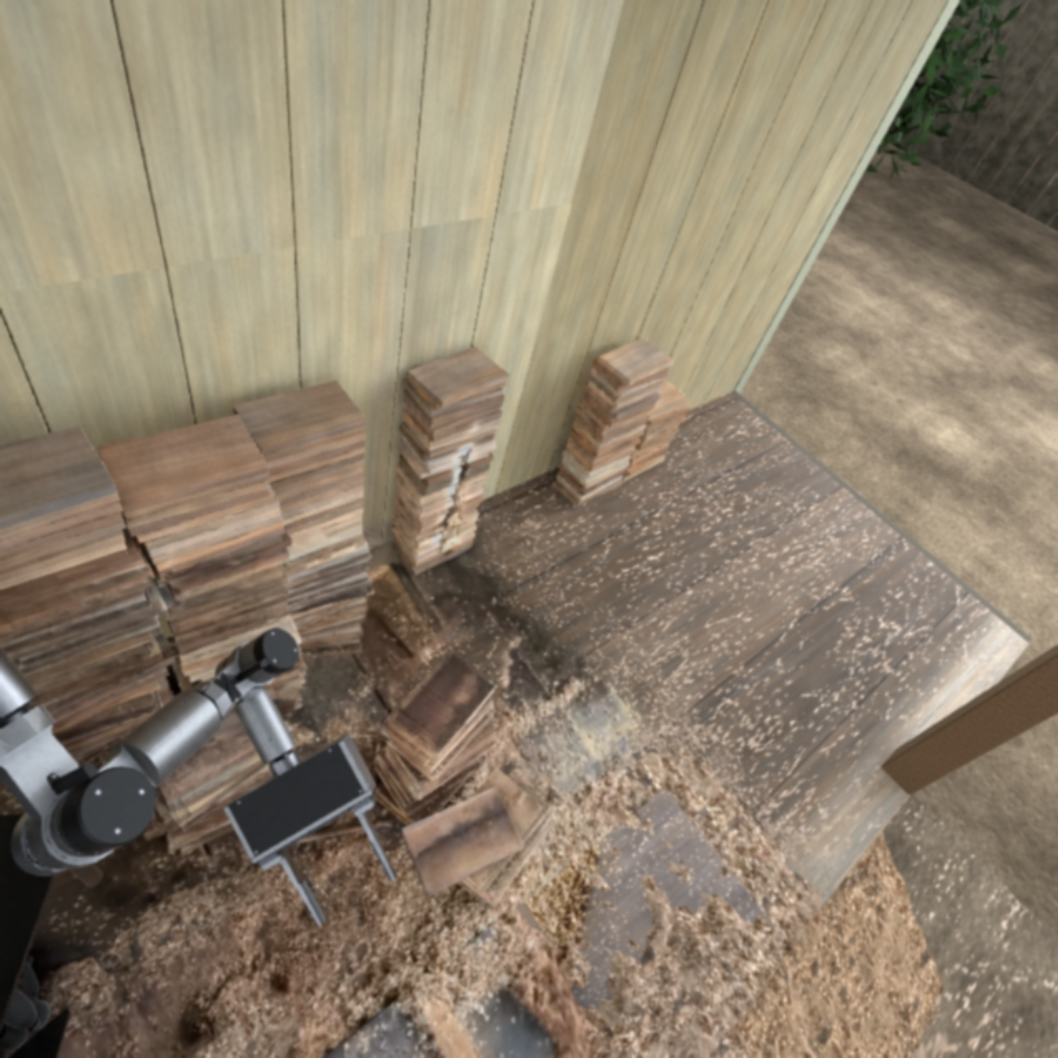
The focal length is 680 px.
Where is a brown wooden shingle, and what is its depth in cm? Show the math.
Position in the image: (485, 820)
Edges: (413, 863), (510, 817)
Span in pixels = √((510 − 413)² + (863 − 817)²) = 107 px
True span ≈ 15.3 cm
Depth = focal length × true span ÷ span in pixels = 680 × 15.3 ÷ 107 = 97.2 cm
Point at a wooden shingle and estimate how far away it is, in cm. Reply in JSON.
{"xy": [174, 510], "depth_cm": 73.2}
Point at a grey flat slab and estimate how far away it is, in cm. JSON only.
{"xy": [606, 929], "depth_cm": 104.4}
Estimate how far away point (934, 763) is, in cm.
125.5
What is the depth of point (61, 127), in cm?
62.0
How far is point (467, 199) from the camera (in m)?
0.96
